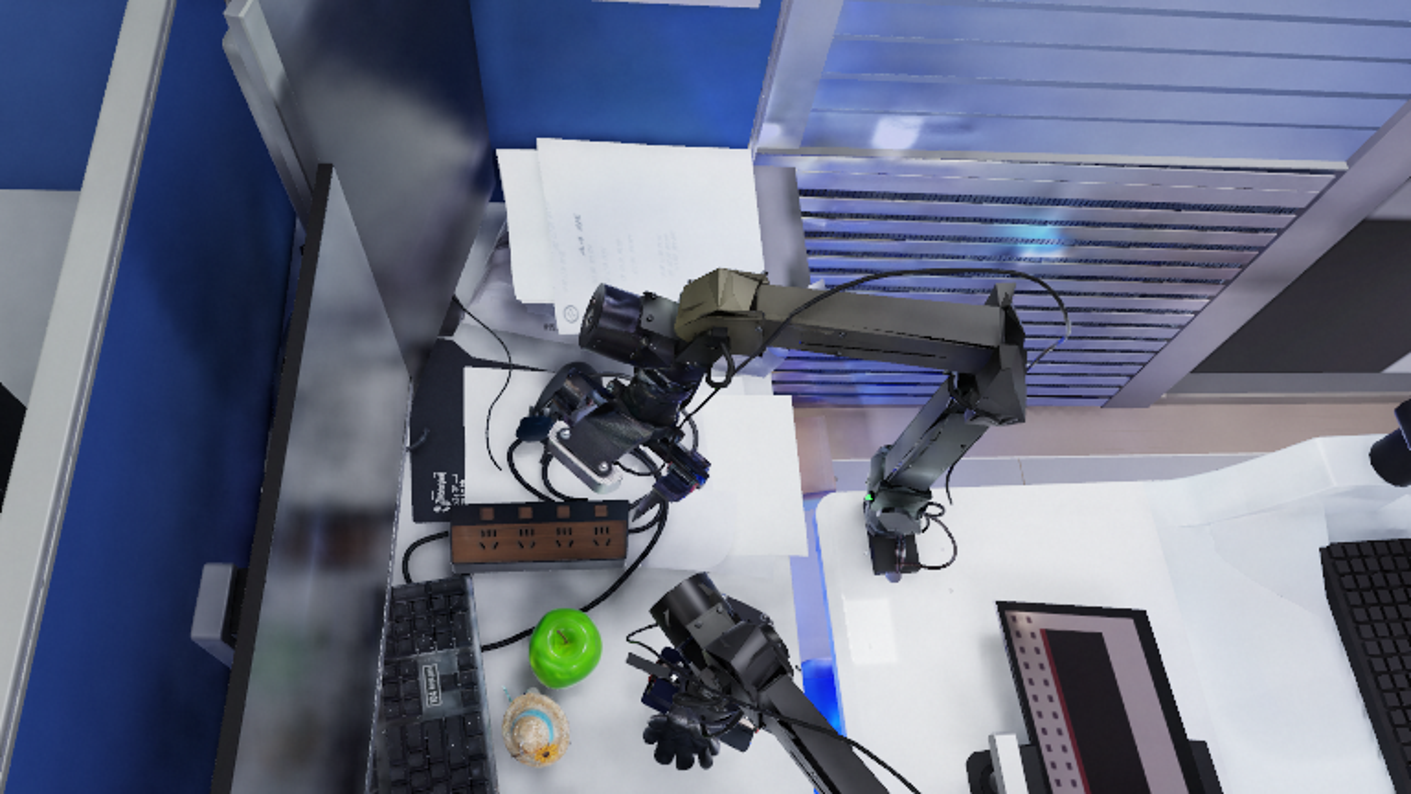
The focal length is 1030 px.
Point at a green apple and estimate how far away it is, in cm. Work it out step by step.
Pixel: (561, 633)
Edges: (564, 608), (564, 689)
Size in the image = 689 − 608 = 81 px
Real size ≈ 8.2 cm
Distance from the camera = focal length × real size ÷ size in the image = 1030 × 8.2 ÷ 81 = 104.3 cm
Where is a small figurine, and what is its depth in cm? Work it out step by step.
Pixel: (528, 725)
Edges: (534, 766), (538, 691)
Size in the image = √((538 − 534)² + (766 − 691)²) = 75 px
Real size ≈ 7.7 cm
Distance from the camera = focal length × real size ÷ size in the image = 1030 × 7.7 ÷ 75 = 105.7 cm
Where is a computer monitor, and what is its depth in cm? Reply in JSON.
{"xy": [335, 622], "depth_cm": 80.8}
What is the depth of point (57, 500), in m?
0.697
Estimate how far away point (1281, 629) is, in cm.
121.5
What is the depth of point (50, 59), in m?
1.128
